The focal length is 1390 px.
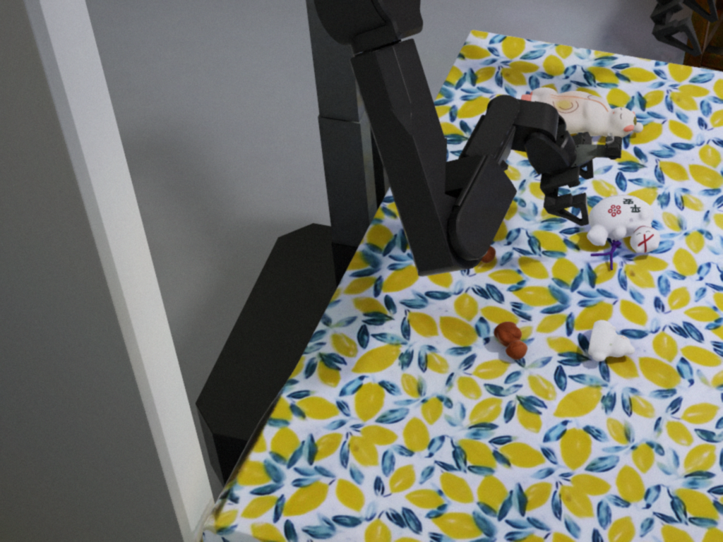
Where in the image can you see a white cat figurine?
[604, 218]

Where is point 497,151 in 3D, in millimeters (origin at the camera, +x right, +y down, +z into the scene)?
(204, -179, 2080)

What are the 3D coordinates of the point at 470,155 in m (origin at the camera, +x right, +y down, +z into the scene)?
(0.163, -0.172, 2.068)

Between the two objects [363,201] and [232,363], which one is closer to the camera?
[363,201]

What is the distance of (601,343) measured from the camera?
213.4 cm

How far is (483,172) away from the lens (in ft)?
6.597

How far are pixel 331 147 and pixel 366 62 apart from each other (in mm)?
455

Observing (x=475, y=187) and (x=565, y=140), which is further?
(x=565, y=140)

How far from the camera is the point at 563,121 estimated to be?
2.189 m

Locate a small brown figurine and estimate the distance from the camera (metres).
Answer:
(505, 332), 2.164 metres

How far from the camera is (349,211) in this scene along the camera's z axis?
248.6 cm

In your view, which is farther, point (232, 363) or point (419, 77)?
point (232, 363)

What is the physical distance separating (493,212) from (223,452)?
0.977 m

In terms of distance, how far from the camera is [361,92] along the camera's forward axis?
1.963 metres

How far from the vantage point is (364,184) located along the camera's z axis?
7.954 ft

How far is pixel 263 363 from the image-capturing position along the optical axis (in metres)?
2.829

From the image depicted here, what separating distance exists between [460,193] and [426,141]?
9.5 centimetres

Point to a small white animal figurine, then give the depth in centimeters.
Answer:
[619,344], 213.1 centimeters

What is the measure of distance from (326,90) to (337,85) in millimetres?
25

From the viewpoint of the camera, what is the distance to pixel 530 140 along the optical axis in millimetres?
2136
